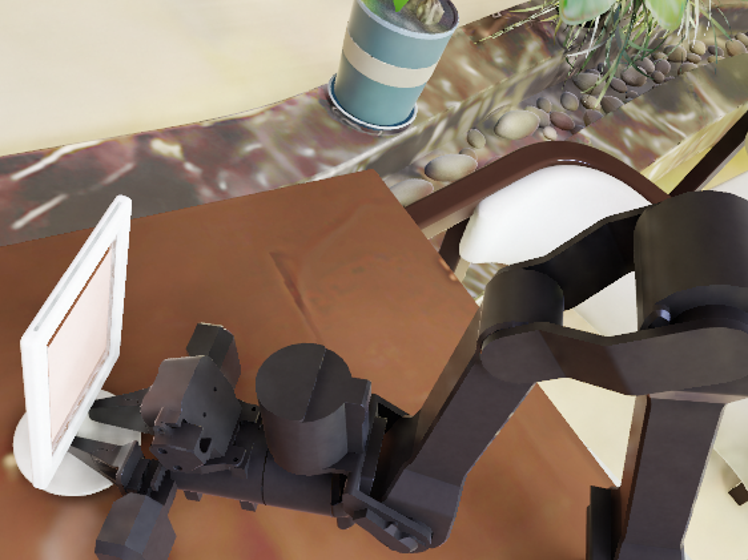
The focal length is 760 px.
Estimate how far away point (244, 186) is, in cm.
156.5
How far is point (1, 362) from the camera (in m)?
0.590
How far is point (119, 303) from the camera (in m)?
0.517
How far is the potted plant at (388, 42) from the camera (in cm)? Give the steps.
Physical size ≈ 21.6 cm
Endpoints: (346, 31), (440, 57)
Size in the image = √((440 - 346)² + (57 - 31)²) = 98 px
Distance from the camera = focal length · physical size / size in the image = 760 · 21.6 / 98 = 167.5 cm
